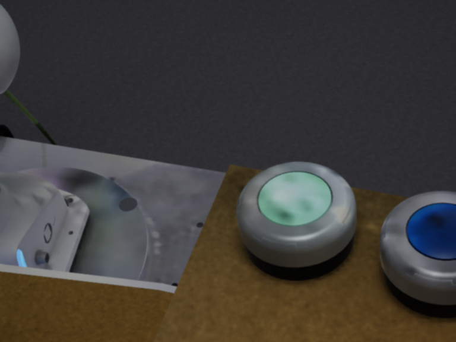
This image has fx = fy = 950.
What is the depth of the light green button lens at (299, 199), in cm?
57.3
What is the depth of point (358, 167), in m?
2.348
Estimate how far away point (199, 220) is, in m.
1.181
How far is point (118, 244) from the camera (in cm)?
115.0
